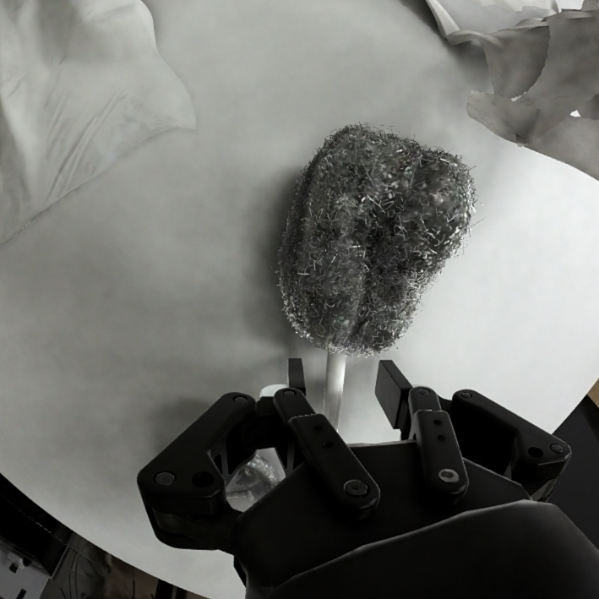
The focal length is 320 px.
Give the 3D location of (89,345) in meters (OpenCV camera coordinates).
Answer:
(-0.131, 0.029, 0.168)

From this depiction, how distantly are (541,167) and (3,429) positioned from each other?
0.476 meters

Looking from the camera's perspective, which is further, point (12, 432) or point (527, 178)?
point (12, 432)

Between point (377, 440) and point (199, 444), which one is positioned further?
point (377, 440)

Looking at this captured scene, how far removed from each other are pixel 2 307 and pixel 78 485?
17.1 centimetres

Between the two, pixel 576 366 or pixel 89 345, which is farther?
pixel 576 366

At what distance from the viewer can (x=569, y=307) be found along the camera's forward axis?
0.179m

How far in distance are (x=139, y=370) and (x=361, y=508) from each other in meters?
0.158

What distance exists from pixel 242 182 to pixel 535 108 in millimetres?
139

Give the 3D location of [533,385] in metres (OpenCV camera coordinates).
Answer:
(0.181, 0.067, 0.195)

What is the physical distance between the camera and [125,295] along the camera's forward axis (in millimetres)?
160

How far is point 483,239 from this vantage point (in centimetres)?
16.2

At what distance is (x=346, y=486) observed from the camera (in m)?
0.067

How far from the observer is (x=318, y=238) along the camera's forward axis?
114 mm

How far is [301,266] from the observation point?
0.125 metres

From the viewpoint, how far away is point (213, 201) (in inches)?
5.89

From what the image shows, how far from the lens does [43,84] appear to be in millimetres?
118

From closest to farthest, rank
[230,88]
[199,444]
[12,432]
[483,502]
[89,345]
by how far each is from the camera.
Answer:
[483,502] < [199,444] < [230,88] < [89,345] < [12,432]

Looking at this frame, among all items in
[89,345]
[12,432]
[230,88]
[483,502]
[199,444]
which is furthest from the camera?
[12,432]

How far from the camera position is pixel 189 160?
0.143m

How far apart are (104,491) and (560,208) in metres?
0.415

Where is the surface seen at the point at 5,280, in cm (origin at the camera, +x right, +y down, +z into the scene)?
(-20.0, -1.1, 15.2)

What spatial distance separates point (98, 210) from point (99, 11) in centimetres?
12.1
